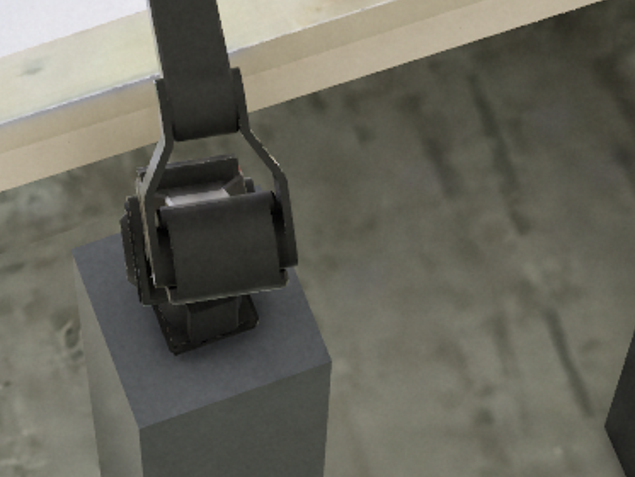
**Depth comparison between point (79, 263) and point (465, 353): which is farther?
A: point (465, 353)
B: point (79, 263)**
A

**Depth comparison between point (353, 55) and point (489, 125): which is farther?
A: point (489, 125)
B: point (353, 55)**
A

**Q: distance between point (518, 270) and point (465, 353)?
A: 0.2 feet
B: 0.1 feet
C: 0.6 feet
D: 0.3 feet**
D

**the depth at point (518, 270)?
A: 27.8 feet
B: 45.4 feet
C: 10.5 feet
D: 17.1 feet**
C

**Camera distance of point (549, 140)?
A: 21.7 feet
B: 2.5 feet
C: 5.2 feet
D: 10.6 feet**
D

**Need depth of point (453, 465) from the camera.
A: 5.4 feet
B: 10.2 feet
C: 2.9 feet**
B

